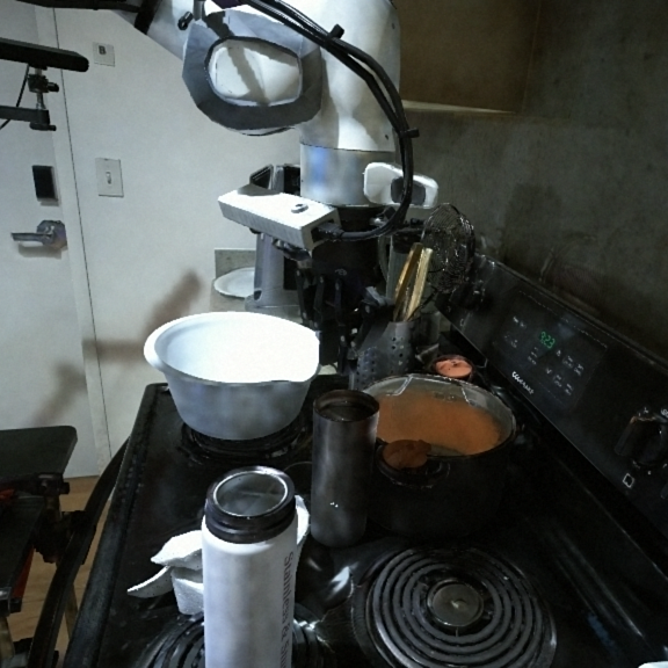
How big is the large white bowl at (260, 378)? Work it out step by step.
Real size ≈ 21.9 cm
Endpoints: (164, 375), (316, 375)
Size in the image = 316 - 164 = 152 px
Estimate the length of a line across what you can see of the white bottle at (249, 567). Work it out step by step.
Real size ≈ 6.9 cm
Endpoints: (202, 567), (295, 567)
Size in the image = 295 - 202 = 93 px
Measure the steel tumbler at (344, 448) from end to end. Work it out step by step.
Real size ≈ 19.6 cm
Endpoints: (342, 547), (346, 389)
Size in the image = √((346 - 342)² + (547 - 389)²) = 158 px
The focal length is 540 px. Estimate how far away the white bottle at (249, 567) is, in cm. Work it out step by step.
Depth = focal length × real size / size in the image = 540 × 6.9 / 93 = 40.1 cm
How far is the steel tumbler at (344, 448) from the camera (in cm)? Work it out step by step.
Depth = focal length × real size / size in the image = 540 × 19.6 / 158 = 67.0 cm
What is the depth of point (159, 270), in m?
1.760
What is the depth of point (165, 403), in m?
0.962
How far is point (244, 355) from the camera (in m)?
1.001
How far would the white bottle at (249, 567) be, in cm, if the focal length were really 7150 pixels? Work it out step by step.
Depth = focal length × real size / size in the image = 7150 × 6.9 / 93 = 530.5 cm
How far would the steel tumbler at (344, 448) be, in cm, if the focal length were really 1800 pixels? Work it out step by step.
Depth = focal length × real size / size in the image = 1800 × 19.6 / 158 = 223.3 cm
